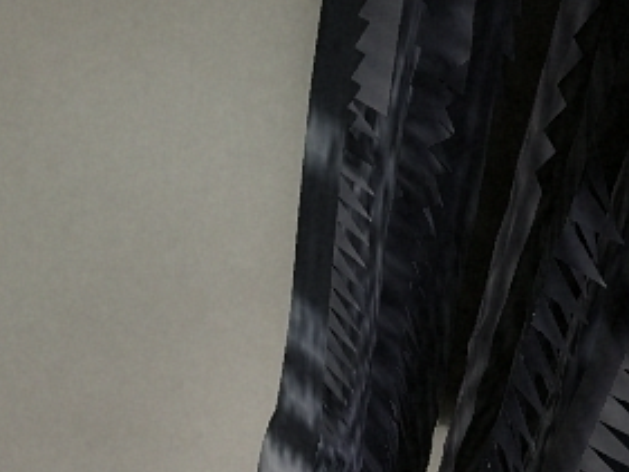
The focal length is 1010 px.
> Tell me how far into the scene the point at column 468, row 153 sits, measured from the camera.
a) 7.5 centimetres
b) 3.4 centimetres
a) 7.5 centimetres
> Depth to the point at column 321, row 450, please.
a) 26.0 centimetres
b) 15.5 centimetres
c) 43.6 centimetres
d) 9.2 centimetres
d) 9.2 centimetres
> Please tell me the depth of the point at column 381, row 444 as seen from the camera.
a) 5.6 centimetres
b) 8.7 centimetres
b) 8.7 centimetres
